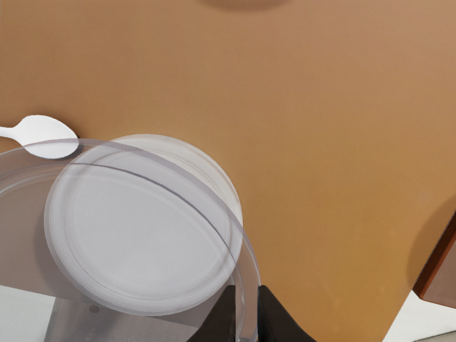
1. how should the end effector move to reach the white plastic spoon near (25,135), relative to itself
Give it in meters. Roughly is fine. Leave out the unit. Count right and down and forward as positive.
-0.13, -0.05, 0.08
